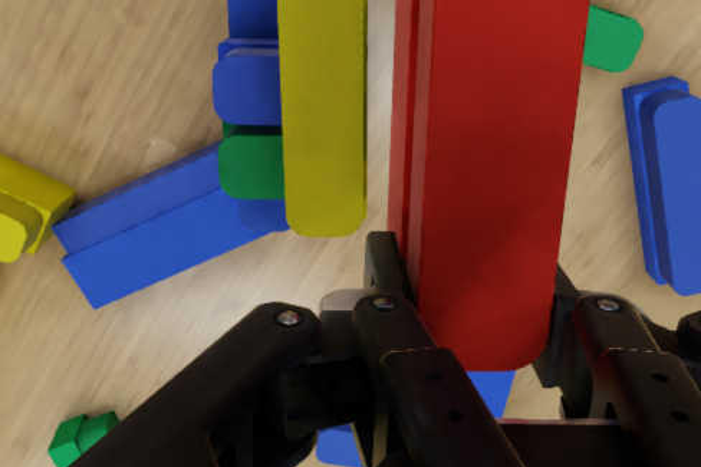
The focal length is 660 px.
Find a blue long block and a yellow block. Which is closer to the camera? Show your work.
Blue long block: pixel (171, 240), depth ≈ 39.3 cm
Yellow block: pixel (339, 95), depth ≈ 22.2 cm
Depths: 22.2 < 39.3
Answer: yellow block
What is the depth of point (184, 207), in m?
0.387
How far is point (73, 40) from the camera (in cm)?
38.7
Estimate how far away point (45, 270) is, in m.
0.436
